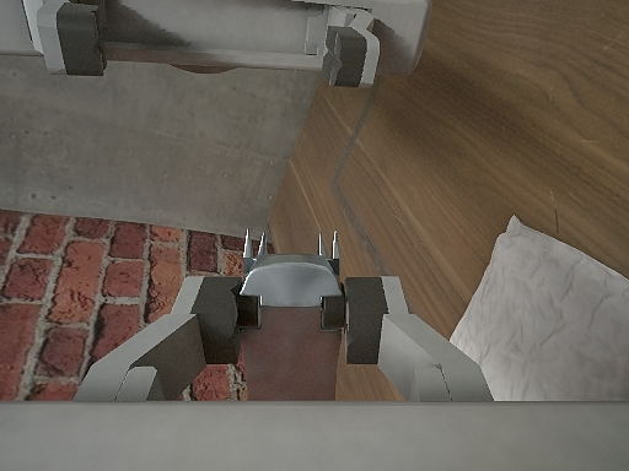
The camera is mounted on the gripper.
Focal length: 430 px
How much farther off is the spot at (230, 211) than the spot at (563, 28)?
The depth of the spot at (230, 211) exceeds that of the spot at (563, 28) by 25.1 inches.
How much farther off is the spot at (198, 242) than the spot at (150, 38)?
The depth of the spot at (198, 242) exceeds that of the spot at (150, 38) by 28.1 inches.
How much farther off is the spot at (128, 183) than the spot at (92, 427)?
The depth of the spot at (128, 183) exceeds that of the spot at (92, 427) by 33.3 inches.
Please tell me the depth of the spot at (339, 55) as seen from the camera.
Along the camera's viewing axis, the spot at (339, 55) is 5.8 inches out.
